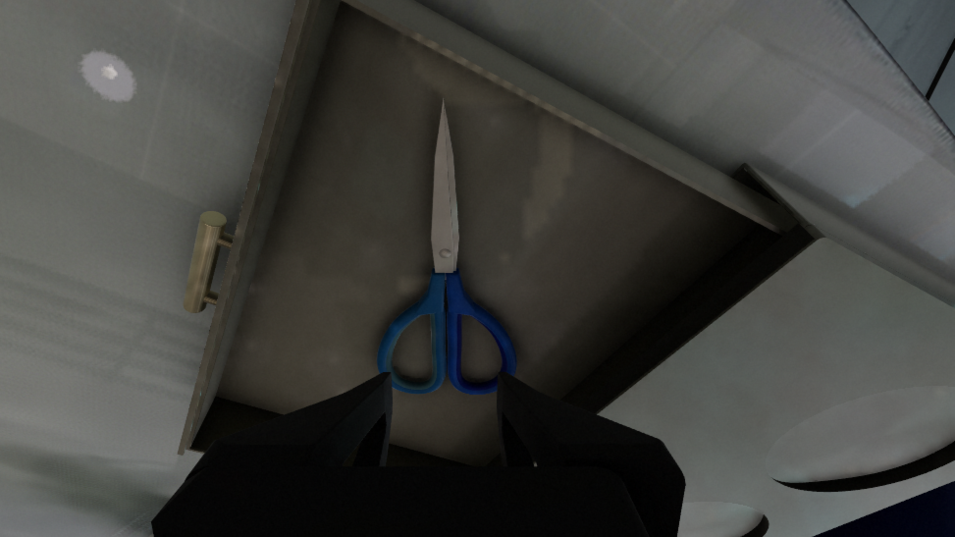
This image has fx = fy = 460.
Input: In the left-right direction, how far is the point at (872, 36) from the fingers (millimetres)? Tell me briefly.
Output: Around 129mm right.
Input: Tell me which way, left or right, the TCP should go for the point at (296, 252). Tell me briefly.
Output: Left!
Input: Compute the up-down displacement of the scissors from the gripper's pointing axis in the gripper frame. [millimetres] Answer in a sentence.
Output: You need 75mm up.
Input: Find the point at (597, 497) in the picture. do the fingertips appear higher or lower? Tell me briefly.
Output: The fingertips are higher in the picture.
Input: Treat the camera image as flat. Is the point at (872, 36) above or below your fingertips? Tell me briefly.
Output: The point at (872, 36) appears above the fingertips in the camera image.
